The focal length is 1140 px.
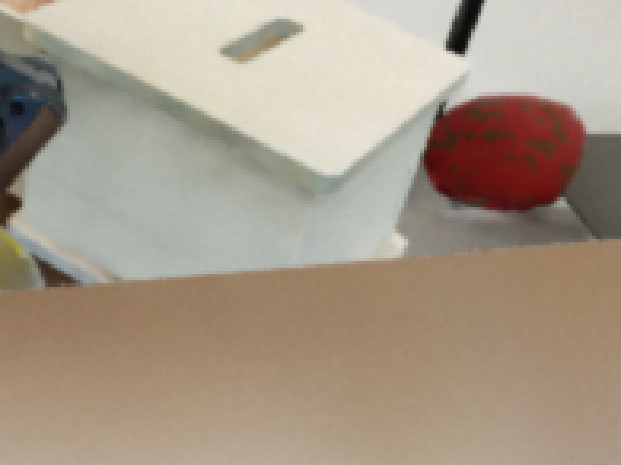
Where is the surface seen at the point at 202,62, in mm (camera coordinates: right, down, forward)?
(-45, -69, 482)

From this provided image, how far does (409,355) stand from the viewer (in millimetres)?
338

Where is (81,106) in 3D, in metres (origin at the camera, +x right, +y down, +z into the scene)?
(-0.096, -0.052, 0.487)

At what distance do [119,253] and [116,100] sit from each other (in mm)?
73

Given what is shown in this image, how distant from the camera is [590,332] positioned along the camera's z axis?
1.218 ft

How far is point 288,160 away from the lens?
439 millimetres

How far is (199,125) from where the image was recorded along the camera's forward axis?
45.3 cm

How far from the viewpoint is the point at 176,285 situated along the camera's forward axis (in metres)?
0.335

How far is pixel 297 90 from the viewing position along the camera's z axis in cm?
48.2

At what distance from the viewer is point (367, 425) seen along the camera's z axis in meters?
0.309

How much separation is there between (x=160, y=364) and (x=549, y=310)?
138 mm

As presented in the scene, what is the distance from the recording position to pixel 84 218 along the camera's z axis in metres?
0.514

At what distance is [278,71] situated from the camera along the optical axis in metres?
0.492

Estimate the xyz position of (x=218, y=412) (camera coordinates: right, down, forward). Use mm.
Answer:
(-24, 48, 298)
